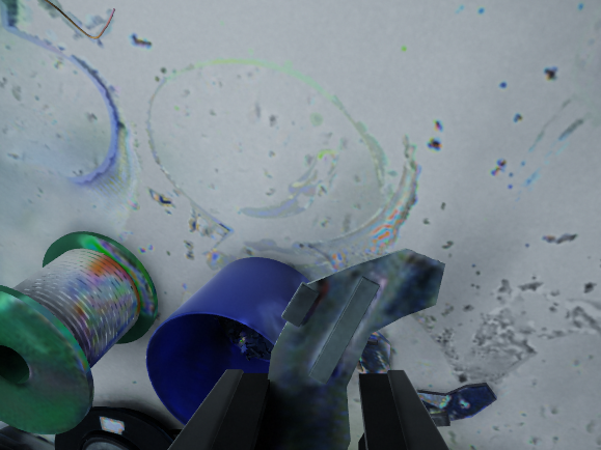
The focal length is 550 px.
Estimate how much forward motion is left before the fingertips draw level with the green spool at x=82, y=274.

4.0 inches

What lateral correction lines the TCP up with the green spool?

left: 4.2 inches

The green spool: how far above or below the gripper axis, as the wrist camera sees it?

up: 0.6 inches

